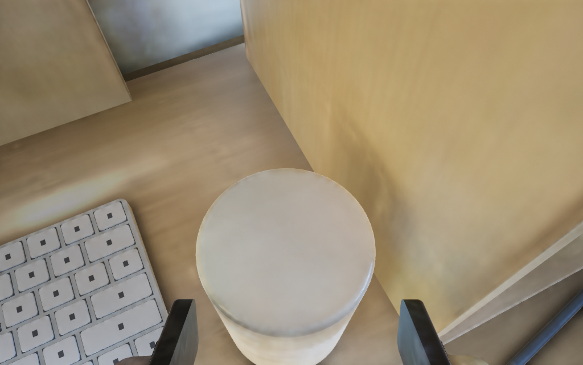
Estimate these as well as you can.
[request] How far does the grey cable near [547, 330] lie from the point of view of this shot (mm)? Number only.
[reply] 249
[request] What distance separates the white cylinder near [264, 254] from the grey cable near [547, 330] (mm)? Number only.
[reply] 186
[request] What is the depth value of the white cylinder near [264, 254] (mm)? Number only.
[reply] 158
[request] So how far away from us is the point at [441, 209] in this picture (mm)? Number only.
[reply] 156
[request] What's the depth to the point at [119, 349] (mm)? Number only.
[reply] 226
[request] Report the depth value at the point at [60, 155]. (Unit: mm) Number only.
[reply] 291
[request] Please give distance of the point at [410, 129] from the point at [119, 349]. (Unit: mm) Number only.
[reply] 179
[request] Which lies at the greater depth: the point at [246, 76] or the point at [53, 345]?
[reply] point at [246, 76]
